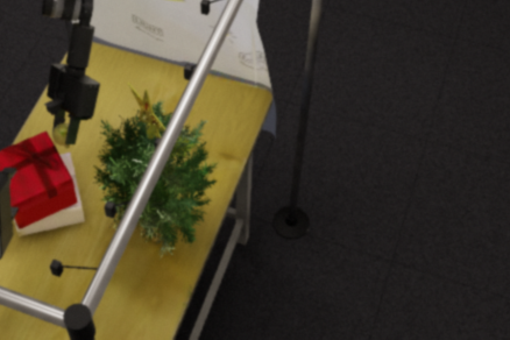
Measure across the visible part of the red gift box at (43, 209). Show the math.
True span ≈ 14.7 cm
Endpoints: (16, 222), (75, 195)
Span in pixels = √((75 − 16)² + (222 − 195)²) = 65 px
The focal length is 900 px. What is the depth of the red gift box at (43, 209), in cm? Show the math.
Depth = focal length × true span / span in pixels = 900 × 14.7 / 65 = 203.5 cm
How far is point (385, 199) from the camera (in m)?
2.993
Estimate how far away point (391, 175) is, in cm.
304.7
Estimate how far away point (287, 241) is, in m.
2.922
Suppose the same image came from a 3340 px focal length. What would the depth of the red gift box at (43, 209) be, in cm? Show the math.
Depth = focal length × true span / span in pixels = 3340 × 14.7 / 65 = 755.4 cm
